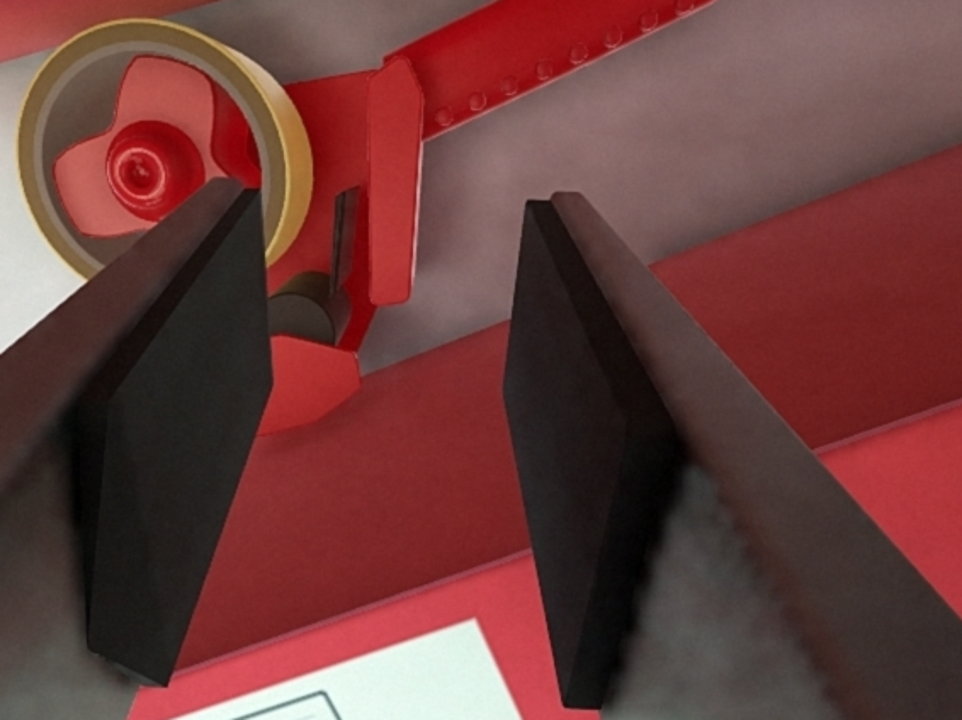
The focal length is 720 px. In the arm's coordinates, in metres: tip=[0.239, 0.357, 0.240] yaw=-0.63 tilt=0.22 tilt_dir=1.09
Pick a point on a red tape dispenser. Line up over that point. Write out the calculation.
Red tape dispenser: at (303, 133)
Where the gripper would land: (421, 203)
Offset right in the picture ≈ -0.043 m
Offset up in the picture ≈ 0.023 m
Picture right, in the arm's axes = (cos(yaw), sin(yaw)) = (cos(-0.63), sin(-0.63)) = (0.808, -0.589)
Picture up, in the arm's axes = (-sin(yaw), cos(yaw)) = (0.589, 0.808)
Move = offset right · picture right + offset up · picture up = -0.043 · (0.808, -0.589) + 0.023 · (0.589, 0.808) = (-0.021, 0.044) m
New position = tip + move = (0.239, 0.357) + (-0.021, 0.044) = (0.218, 0.401) m
Length of the move = √((-0.021)² + 0.044²) = 0.049 m
Lined up before the move (within 0.02 m)? 0.049 ≥ 0.02, so no
